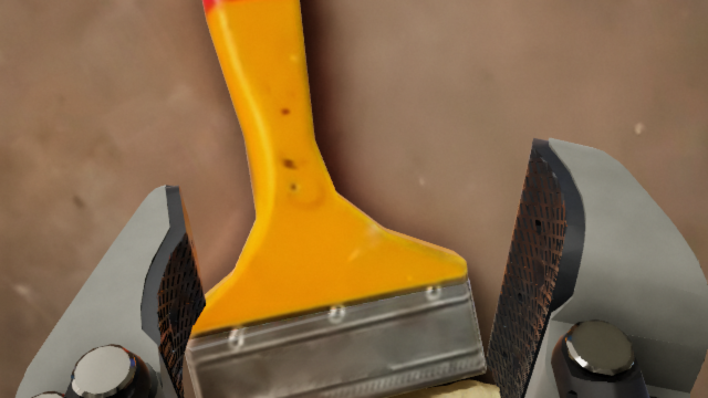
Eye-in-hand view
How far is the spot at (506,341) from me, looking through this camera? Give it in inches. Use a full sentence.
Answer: From the lens, the spot at (506,341) is about 4.9in away.
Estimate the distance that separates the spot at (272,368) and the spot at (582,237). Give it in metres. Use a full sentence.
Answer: In the real scene, the spot at (272,368) and the spot at (582,237) are separated by 0.146m, point to point.
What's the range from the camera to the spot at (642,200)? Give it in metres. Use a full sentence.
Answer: From the lens, the spot at (642,200) is about 0.089m away.
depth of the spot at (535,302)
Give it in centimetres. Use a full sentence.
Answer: The camera is separated from the spot at (535,302) by 10.5cm.
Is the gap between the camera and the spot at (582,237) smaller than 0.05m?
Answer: no
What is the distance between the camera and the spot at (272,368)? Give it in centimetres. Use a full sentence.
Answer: The camera is separated from the spot at (272,368) by 21.1cm.
